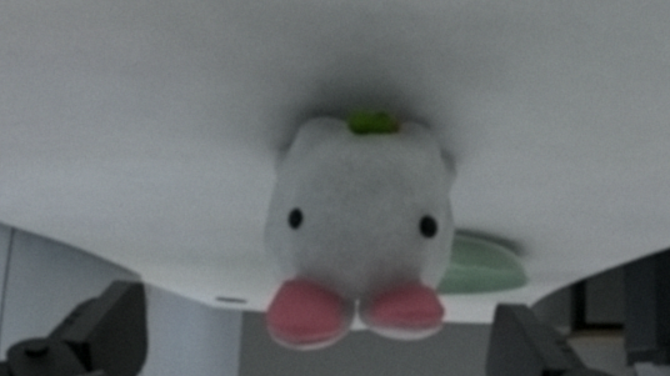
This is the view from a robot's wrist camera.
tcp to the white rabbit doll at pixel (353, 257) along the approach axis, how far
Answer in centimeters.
approximately 4.1 cm
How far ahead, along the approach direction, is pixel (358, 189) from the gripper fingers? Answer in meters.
approximately 0.044 m
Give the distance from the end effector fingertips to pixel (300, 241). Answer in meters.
approximately 0.051 m
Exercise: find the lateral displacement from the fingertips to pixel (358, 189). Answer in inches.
0.4 in to the right
